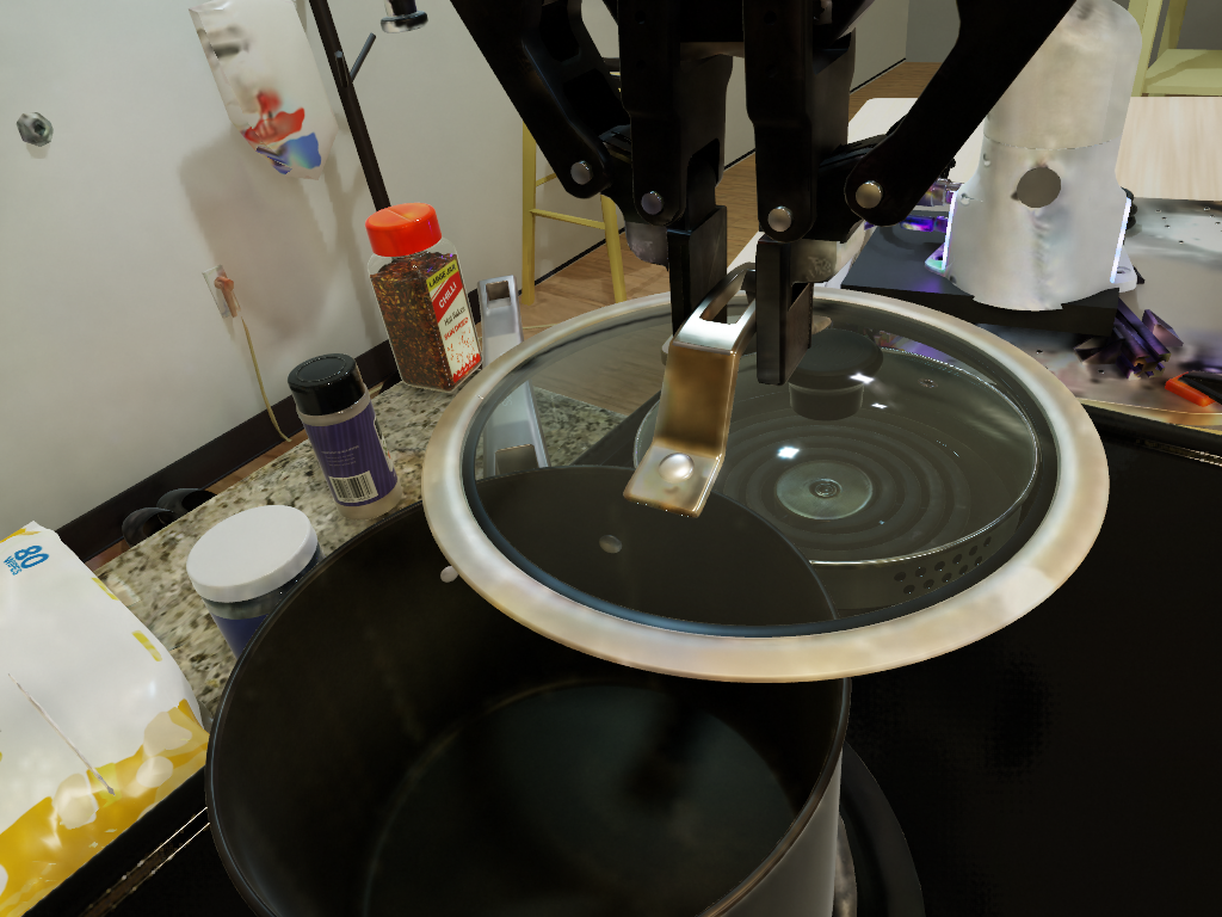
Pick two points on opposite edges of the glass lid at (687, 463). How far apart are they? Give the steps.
Physical size ~ 16.9 cm
Endpoints: (450, 403), (1080, 563)
Apparent size = sqrt((1080 - 450)**2 + (563 - 403)**2) = 650 px
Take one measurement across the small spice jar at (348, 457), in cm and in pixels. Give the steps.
Physical size ~ 4.5 cm
Endpoints: (321, 467), (386, 444)
Apparent size = sqrt((386 - 321)**2 + (467 - 444)**2) = 69 px
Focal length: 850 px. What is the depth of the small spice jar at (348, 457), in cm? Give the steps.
Depth = focal length * physical size / apparent size = 850 * 4.5 / 69 = 55.4 cm
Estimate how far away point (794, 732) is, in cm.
30.2
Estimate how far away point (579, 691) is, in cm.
36.1
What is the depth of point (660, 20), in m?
0.17
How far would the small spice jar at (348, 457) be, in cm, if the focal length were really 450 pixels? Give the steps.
Depth = focal length * physical size / apparent size = 450 * 4.5 / 69 = 29.3 cm
